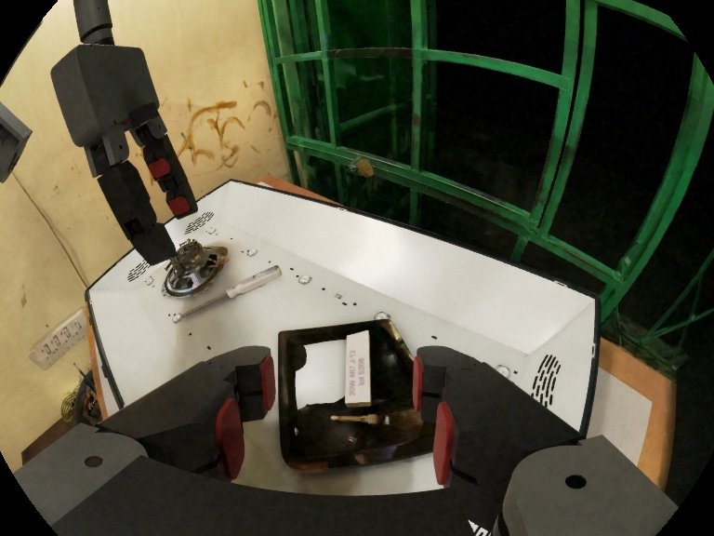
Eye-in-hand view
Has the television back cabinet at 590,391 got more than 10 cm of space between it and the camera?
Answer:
yes
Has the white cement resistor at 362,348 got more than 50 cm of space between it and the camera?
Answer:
no
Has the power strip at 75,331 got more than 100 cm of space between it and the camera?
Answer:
no
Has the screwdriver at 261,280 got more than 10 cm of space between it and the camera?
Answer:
yes
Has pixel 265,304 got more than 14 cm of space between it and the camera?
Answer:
yes
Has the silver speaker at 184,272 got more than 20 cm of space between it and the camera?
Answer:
yes
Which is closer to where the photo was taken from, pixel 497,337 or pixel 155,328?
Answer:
pixel 497,337
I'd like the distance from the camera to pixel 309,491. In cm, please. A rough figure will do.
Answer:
approximately 18 cm
